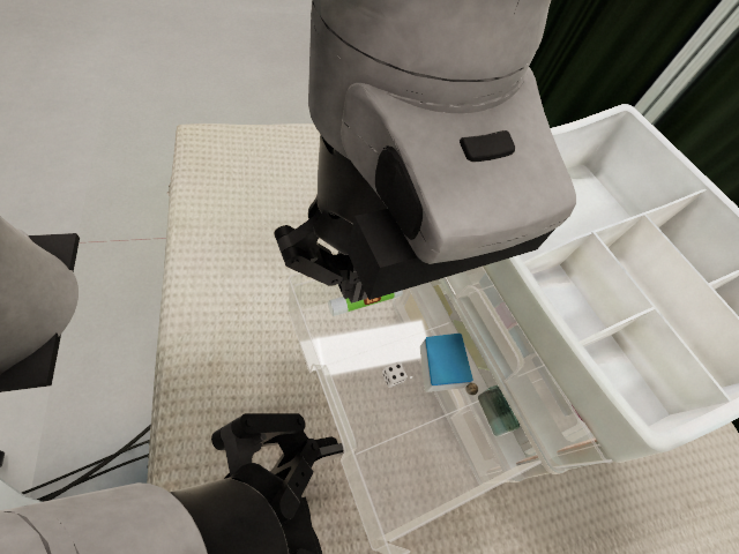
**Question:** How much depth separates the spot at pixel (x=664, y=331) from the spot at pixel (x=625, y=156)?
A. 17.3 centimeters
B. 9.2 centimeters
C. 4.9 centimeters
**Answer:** B.

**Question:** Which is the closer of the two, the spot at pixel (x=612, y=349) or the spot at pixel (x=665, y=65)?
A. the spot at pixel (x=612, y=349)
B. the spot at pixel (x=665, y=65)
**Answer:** A.

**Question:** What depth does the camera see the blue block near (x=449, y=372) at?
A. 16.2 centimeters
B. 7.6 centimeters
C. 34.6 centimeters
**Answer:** C.

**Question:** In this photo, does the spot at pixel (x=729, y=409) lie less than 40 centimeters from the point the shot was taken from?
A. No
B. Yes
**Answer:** B.

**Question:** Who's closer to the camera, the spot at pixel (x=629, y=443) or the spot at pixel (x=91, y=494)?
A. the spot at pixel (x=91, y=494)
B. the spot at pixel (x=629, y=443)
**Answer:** A.

